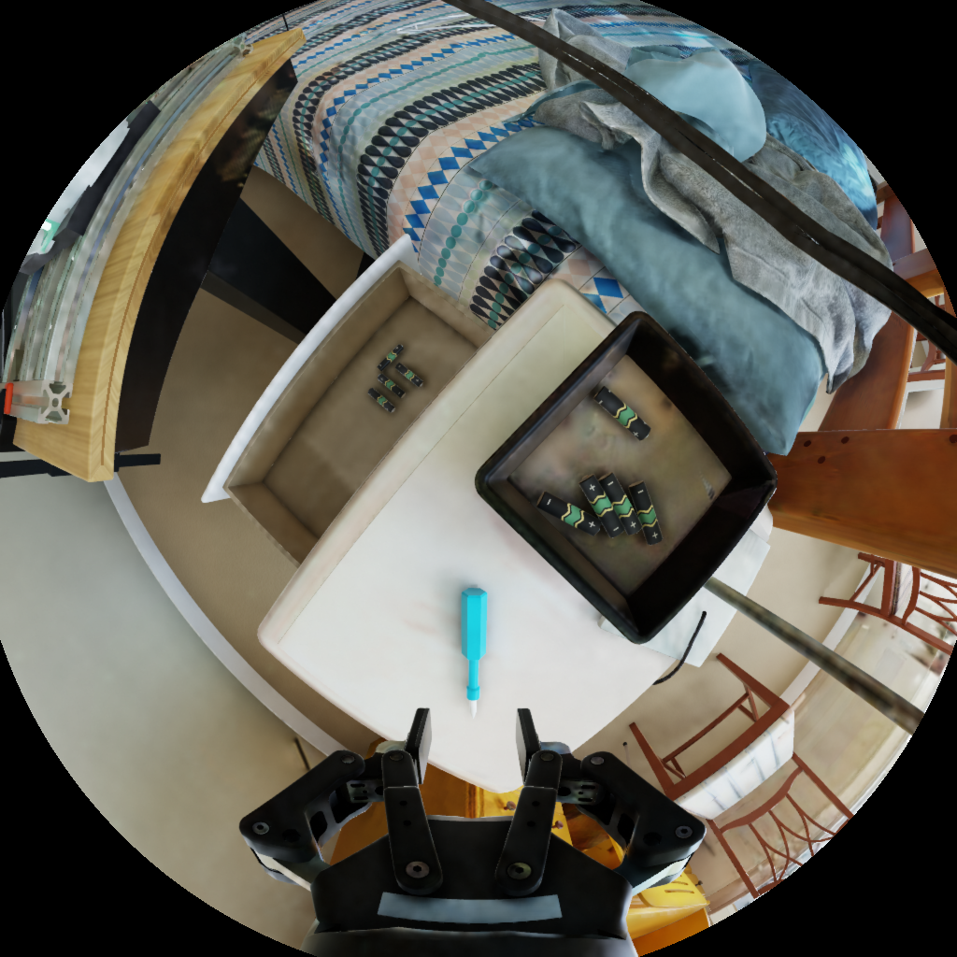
Right now, the large battery at pixel [616, 525] is 160 millimetres from the gripper tips.
The toy screwdriver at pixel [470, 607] sits 124 millimetres from the gripper's fingertips.
The left-right offset of pixel [430, 367] with respect to the end effector is 60 millimetres to the left.
